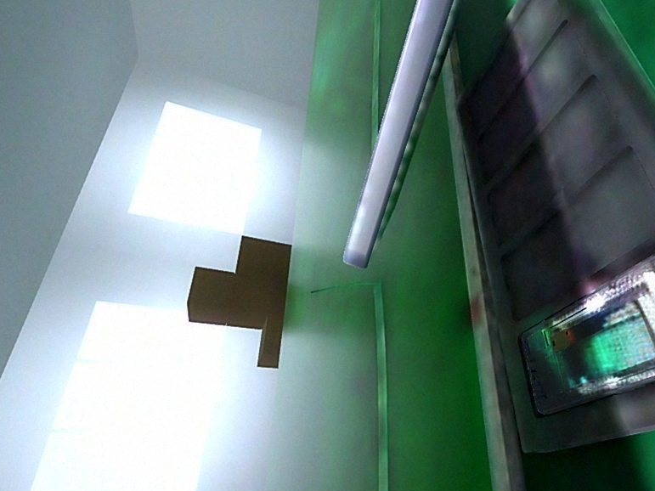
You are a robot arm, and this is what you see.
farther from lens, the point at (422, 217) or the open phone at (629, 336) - The point at (422, 217).
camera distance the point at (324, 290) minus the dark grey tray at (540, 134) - 1019 mm.
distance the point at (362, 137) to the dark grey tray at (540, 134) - 918 mm.
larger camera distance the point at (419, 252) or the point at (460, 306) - The point at (419, 252).
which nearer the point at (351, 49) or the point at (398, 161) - The point at (398, 161).
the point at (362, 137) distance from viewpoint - 1281 mm.
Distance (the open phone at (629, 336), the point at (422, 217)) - 464 mm.
